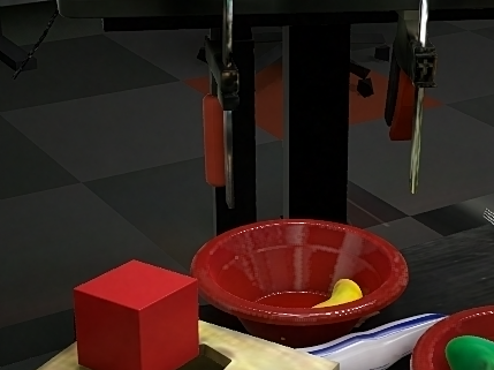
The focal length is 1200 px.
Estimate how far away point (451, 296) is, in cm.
104.0
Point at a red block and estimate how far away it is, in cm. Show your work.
Position in the image: (158, 321)
Opposite edges: (76, 327), (198, 324)
Size in pixels = √((198 - 76)² + (327 - 324)²) = 122 px
Actual size ≈ 6.5 cm
Distance = focal length · actual size / size in pixels = 1200 · 6.5 / 122 = 63.9 cm
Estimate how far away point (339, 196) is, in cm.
136.1
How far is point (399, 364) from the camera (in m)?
0.936
